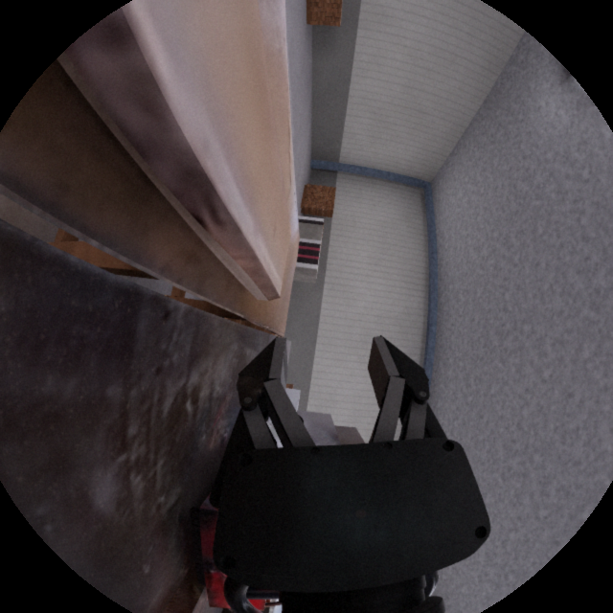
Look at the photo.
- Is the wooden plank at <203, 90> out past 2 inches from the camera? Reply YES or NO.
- YES
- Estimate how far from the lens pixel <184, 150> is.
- 3.4 inches
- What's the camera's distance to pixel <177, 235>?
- 7.6 inches
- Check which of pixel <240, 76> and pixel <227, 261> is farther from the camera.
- pixel <227, 261>
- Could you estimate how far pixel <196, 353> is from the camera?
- 10.0 inches
